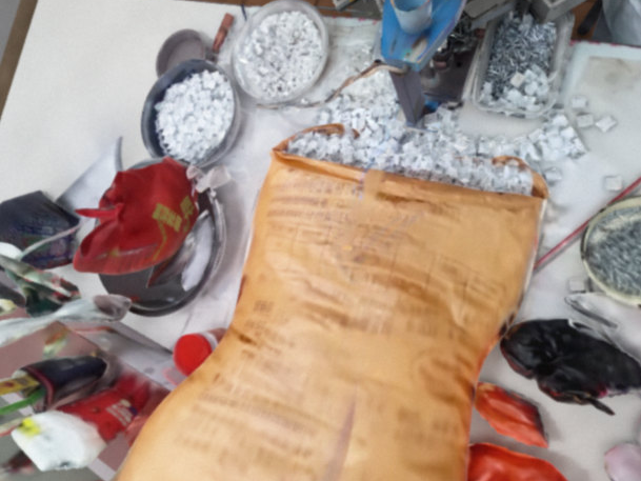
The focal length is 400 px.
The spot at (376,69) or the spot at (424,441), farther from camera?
spot at (424,441)
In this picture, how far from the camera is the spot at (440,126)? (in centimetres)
80.5
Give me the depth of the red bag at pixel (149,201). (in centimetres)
76.8
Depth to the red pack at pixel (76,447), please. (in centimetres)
63.4
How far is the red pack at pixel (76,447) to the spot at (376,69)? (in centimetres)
74.4
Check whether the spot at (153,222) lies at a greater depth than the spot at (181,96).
nope
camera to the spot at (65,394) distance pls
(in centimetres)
75.8
